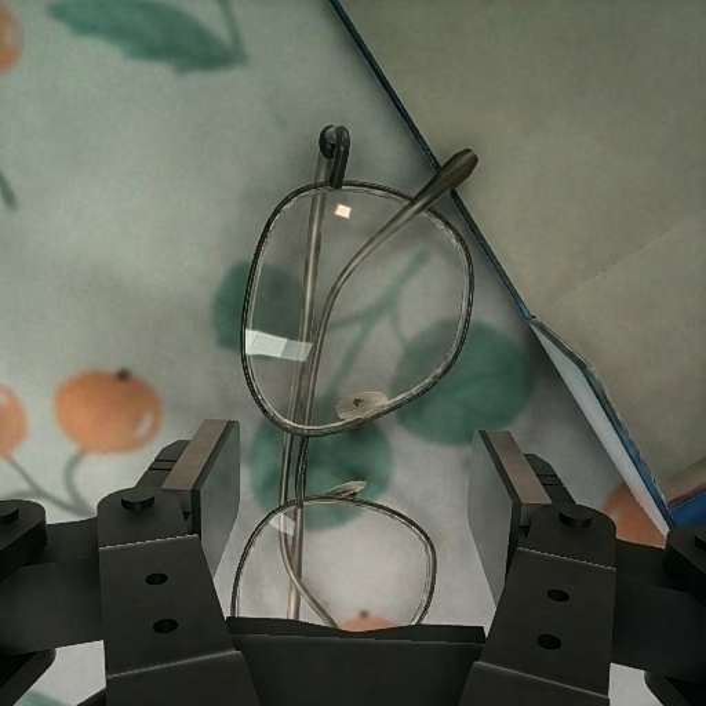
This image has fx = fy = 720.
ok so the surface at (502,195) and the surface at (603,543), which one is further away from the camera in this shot The surface at (502,195).
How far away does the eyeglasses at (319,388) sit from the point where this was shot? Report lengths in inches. 5.9 inches.
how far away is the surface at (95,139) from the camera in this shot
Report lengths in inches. 5.9 inches.
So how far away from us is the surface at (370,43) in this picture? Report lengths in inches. 5.7 inches.
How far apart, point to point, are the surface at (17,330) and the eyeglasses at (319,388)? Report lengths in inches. 2.8 inches.
